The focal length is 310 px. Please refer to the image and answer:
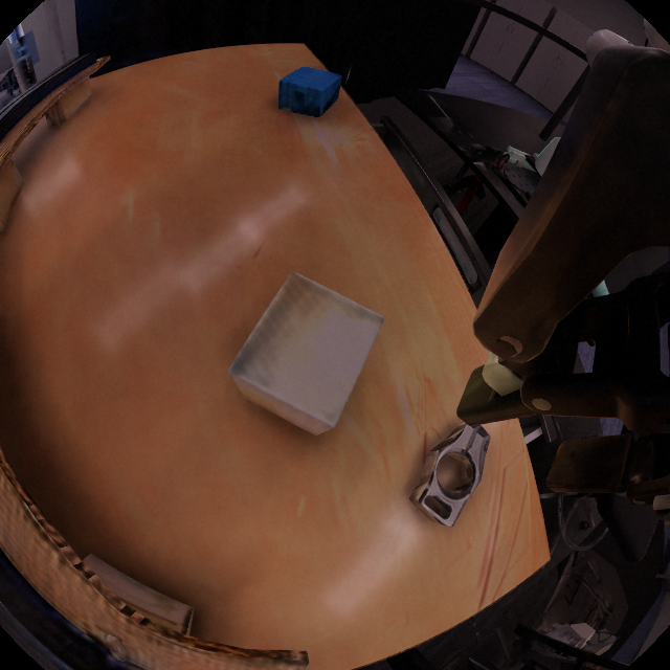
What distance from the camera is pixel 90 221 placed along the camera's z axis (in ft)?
0.526

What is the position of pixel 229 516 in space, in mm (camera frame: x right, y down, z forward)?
(-48, 84, 118)

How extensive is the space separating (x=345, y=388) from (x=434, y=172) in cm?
195.6

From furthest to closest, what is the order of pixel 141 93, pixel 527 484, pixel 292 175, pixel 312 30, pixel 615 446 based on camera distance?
pixel 312 30 → pixel 141 93 → pixel 292 175 → pixel 527 484 → pixel 615 446

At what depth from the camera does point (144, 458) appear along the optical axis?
0.119 m

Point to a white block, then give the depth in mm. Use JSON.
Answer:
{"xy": [284, 357], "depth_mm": 100}

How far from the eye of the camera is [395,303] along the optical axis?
17.4cm

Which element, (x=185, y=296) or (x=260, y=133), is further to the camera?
(x=260, y=133)

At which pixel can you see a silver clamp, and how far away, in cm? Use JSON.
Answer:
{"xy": [454, 445], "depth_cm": 13.6}

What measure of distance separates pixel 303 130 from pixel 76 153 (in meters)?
0.229

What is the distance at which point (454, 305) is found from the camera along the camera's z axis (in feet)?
0.596

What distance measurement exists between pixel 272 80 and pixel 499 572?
0.494 metres

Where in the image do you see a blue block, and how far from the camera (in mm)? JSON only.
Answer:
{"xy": [319, 92], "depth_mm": 213}

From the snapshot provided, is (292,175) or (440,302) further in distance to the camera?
(292,175)

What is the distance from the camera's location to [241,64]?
28.3 centimetres

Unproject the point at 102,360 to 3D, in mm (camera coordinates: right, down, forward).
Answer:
(-126, 14, 131)

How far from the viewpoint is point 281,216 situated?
18.4cm

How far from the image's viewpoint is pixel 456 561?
12.4cm

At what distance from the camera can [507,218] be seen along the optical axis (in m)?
0.563

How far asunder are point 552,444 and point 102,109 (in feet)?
5.739
